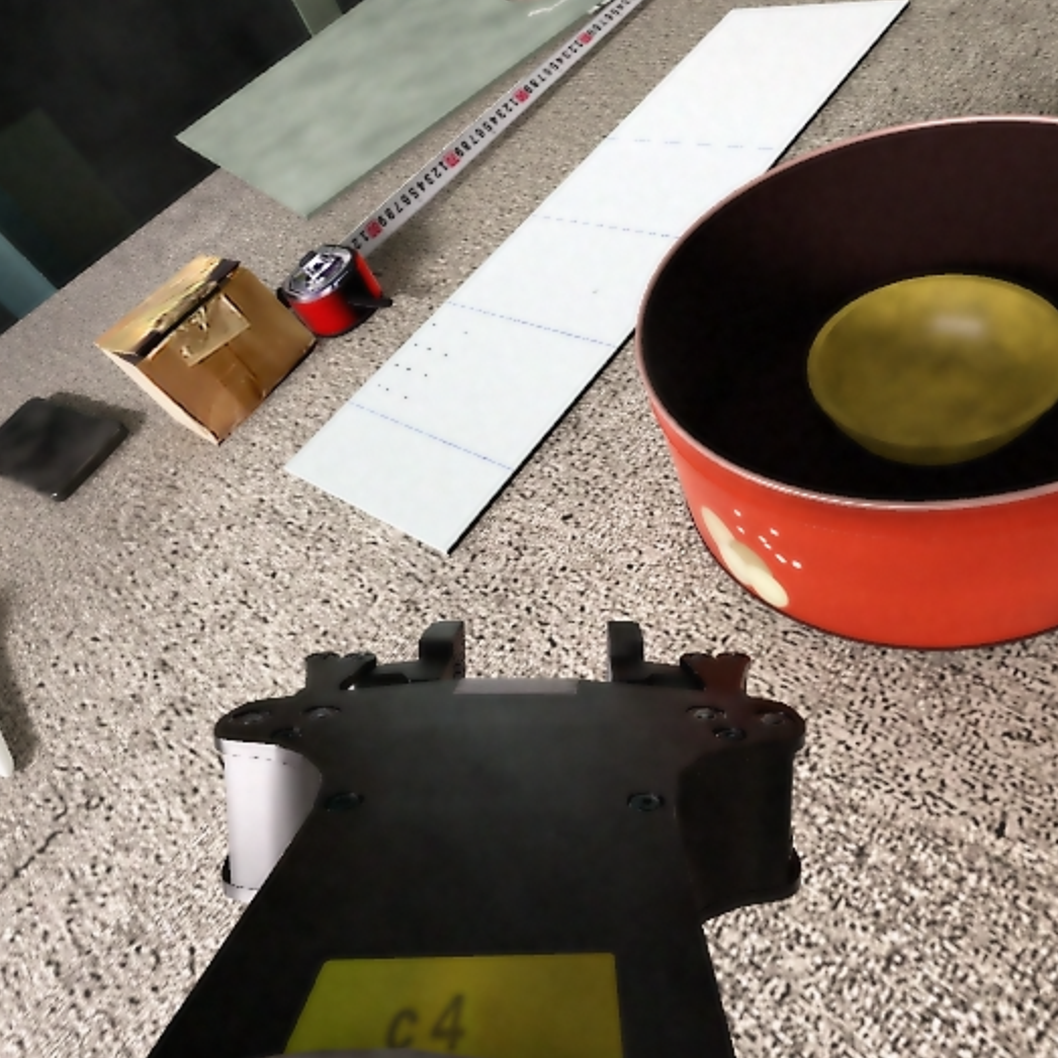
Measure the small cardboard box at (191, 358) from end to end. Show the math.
Real size ≈ 10.9 cm
Opposite edges: (152, 398), (264, 286)
Apparent size = √((264 - 152)² + (398 - 286)²) = 158 px
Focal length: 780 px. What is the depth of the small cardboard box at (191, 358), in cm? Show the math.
Depth = focal length × real size / apparent size = 780 × 10.9 / 158 = 53.8 cm
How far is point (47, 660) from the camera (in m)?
0.459
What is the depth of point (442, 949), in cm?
6.7
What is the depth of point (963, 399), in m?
0.352
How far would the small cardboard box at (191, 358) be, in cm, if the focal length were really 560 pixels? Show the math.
Depth = focal length × real size / apparent size = 560 × 10.9 / 158 = 38.6 cm
